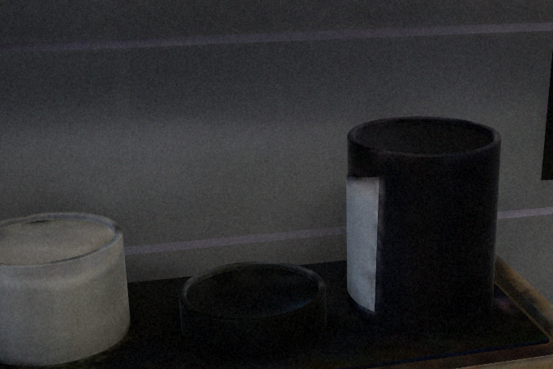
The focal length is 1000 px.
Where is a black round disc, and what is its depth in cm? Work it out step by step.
Location: (222, 306)
Opposite edges: (180, 313), (325, 304)
Size in pixels = sqrt((325 - 180)^2 + (313 - 304)^2) = 145 px
Physical size: about 6.2 cm
Distance from the camera = focal length * physical size / size in pixels = 1000 * 6.2 / 145 = 42.8 cm
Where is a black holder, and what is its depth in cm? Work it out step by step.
Location: (413, 284)
Opposite edges: (346, 223), (497, 226)
Size in pixels = sqrt((497 - 346)^2 + (226 - 223)^2) = 151 px
Physical size: about 6.7 cm
Distance from the camera = focal length * physical size / size in pixels = 1000 * 6.7 / 151 = 44.4 cm
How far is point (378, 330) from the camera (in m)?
0.444
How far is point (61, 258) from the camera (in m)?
0.407
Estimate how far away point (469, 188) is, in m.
0.423
